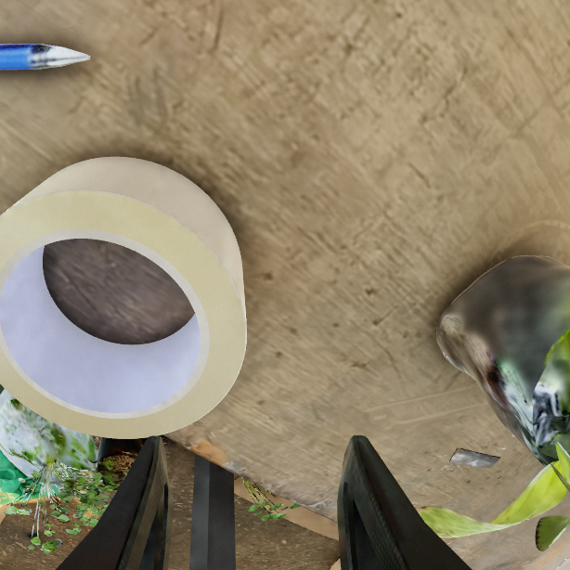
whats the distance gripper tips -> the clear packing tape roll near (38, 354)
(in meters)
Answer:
0.109
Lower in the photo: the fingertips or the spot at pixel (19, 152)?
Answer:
the fingertips
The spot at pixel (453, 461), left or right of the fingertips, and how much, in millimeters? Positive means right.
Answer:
102
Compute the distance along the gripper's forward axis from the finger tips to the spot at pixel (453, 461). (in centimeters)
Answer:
3.6
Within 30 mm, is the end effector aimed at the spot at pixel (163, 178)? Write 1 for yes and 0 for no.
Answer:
0
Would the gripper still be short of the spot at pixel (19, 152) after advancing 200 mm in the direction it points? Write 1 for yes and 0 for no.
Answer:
0
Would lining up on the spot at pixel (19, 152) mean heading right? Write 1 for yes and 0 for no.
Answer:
0
